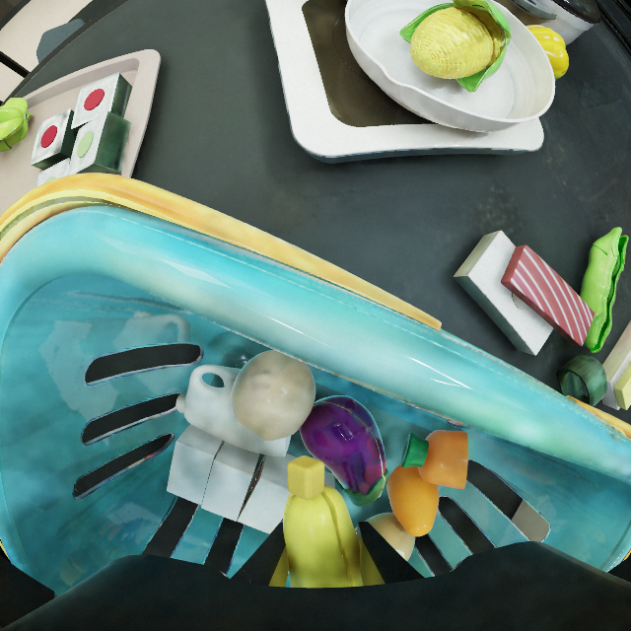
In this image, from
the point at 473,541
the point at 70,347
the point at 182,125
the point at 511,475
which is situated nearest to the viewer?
the point at 70,347

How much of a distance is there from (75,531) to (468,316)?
0.803 ft

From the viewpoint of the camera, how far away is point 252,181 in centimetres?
16.5

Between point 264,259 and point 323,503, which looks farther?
point 323,503

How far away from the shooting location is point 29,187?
0.160 m

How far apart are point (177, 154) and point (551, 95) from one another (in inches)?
8.62

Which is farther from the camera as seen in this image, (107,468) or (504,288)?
(107,468)

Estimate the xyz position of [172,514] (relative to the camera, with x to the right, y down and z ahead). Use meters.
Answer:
(-0.109, 0.152, 0.183)

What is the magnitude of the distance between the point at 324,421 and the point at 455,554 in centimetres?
12.7

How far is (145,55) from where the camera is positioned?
14.4 centimetres

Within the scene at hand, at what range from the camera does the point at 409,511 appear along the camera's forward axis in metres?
0.148

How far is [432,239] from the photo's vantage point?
16.8cm

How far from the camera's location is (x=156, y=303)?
9.4 centimetres

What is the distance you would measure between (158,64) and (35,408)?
22.2 centimetres

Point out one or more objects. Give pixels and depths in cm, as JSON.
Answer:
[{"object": "dark green ring", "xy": [579, 371], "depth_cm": 14.9}, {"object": "yellow toy", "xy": [311, 527], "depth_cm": 8.2}, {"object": "long green vegetable", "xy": [604, 266], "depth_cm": 14.6}, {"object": "orange carrot", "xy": [437, 468], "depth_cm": 14.4}]

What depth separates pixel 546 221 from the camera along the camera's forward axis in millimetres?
166

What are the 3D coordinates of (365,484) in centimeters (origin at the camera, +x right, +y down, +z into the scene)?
(2.7, 9.2, 14.9)

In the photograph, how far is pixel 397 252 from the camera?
0.169 meters
